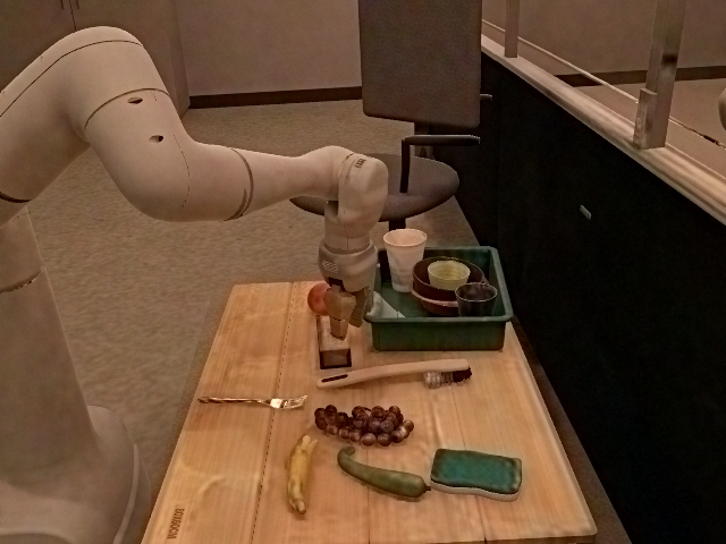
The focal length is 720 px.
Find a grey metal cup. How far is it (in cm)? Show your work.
Location: (473, 298)
Endpoints: (457, 300), (495, 300)
Span in pixels = 495 − 457 = 38 px
True span ≈ 7.0 cm
Distance from the camera = focal length × true span / span in pixels = 720 × 7.0 / 38 = 132.6 cm
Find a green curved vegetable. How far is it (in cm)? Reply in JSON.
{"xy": [401, 478], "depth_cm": 98.2}
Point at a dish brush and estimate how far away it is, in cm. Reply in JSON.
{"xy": [449, 372], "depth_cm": 124.2}
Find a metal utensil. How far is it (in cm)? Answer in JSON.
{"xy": [275, 401], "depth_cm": 120.5}
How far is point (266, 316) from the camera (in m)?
1.490
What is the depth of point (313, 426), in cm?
114.7
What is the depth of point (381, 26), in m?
2.126
